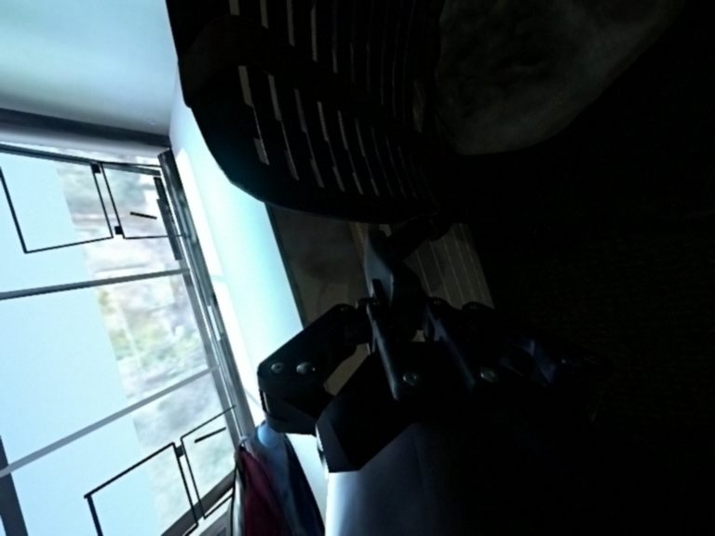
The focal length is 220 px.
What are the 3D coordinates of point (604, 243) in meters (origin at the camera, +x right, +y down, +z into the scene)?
(0.681, -0.068, 0.618)

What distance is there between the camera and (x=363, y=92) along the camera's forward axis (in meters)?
0.271

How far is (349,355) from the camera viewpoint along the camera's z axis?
0.123 metres

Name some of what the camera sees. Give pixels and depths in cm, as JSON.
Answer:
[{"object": "curved dark brown band", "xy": [238, 36], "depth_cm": 18.8}]

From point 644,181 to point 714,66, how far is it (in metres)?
0.416

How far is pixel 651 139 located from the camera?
0.958ft

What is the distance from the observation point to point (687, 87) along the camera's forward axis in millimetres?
290

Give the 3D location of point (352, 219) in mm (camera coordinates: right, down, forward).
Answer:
(-6, -57, 260)

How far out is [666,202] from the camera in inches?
11.05

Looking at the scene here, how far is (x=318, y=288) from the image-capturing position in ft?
1.410

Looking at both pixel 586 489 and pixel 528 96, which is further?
pixel 528 96

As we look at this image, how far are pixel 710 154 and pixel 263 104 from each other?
50.7 centimetres

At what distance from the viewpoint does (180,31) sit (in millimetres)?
201

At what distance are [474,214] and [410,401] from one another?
0.447 m

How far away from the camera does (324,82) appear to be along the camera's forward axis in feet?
0.773

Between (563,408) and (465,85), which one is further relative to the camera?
(465,85)

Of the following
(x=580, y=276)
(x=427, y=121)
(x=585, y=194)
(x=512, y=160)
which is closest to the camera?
(x=512, y=160)

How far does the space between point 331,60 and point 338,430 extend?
0.355 m
